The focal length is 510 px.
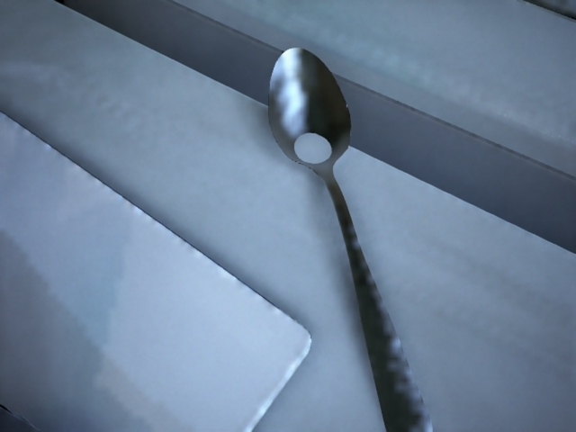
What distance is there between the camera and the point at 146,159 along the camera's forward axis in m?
0.212

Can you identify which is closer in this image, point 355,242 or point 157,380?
point 157,380

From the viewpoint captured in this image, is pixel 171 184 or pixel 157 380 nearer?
pixel 157 380

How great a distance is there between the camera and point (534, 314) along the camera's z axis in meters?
0.187

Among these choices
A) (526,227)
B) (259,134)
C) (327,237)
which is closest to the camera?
(327,237)

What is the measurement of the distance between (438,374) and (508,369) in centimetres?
2.5

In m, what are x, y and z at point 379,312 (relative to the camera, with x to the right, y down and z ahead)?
(0.032, 0.034, 0.178)

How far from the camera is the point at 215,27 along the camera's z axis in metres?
0.294

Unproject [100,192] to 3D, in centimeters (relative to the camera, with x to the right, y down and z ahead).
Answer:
(-7.0, -0.9, 19.2)

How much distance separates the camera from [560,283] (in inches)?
7.63

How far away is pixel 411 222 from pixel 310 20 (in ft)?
0.424

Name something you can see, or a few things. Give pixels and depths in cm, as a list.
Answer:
- metal spoon (310, 81): 22.2 cm

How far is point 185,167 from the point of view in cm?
21.1

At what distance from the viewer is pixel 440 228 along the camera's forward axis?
203 mm

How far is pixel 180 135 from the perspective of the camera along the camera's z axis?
0.218m

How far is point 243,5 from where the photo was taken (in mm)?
276

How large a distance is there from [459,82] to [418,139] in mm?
40

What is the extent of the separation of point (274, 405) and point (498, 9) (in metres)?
0.244
